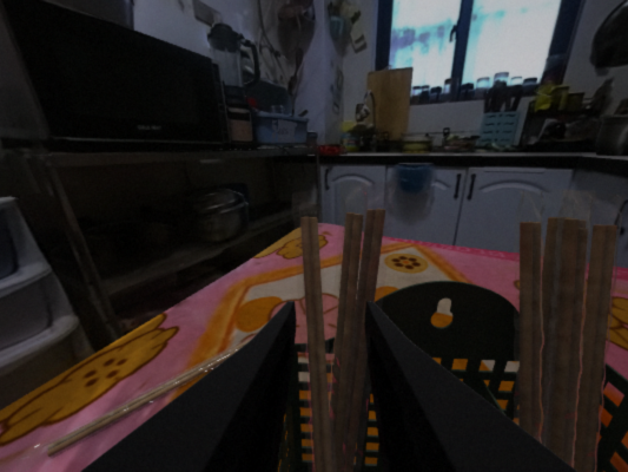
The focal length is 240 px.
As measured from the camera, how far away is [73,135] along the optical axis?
1.976 feet

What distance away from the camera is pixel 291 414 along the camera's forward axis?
0.161 metres

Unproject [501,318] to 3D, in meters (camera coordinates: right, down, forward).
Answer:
(0.105, 0.045, 0.120)

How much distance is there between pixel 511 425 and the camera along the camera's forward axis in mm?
39

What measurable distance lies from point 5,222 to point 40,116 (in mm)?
234

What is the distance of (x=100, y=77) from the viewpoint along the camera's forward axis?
0.620m

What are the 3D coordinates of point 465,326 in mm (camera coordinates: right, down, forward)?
(88, 51, 124)

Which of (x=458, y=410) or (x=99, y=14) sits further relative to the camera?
(x=99, y=14)

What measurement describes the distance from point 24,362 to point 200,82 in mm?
866

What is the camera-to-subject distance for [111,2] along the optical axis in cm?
63.3

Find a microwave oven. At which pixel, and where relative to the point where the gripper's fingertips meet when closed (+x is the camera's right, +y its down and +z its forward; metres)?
(124, 103), offset (-0.481, -0.374, 0.558)

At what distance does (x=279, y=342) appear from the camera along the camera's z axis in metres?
0.079

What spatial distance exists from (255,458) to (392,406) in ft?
0.152

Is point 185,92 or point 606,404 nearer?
point 606,404

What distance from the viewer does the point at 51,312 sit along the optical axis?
625 mm

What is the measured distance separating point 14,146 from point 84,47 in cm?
26.4

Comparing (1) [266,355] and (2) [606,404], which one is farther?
(2) [606,404]

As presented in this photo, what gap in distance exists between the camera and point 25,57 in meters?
0.527
